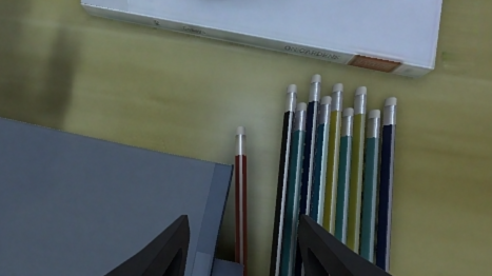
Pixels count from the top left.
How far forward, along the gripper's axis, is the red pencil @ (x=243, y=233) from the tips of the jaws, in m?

The red pencil @ (x=243, y=233) is 0.013 meters ahead.

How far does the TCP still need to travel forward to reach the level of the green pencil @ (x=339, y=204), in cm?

Looks like 2.4 centimeters.

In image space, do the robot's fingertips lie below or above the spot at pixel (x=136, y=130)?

The robot's fingertips appear below the spot at pixel (x=136, y=130) in the photo.

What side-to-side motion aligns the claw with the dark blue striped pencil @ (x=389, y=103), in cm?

Probably 9.6 centimeters to the right.

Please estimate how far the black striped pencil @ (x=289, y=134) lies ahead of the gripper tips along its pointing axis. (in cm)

4.7 centimeters in the pointing direction.

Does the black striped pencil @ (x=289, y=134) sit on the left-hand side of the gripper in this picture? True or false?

False

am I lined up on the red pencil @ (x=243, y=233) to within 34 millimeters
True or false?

True

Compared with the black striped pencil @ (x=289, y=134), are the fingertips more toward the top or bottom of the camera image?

The fingertips are nearer the bottom of the camera image than the black striped pencil @ (x=289, y=134).

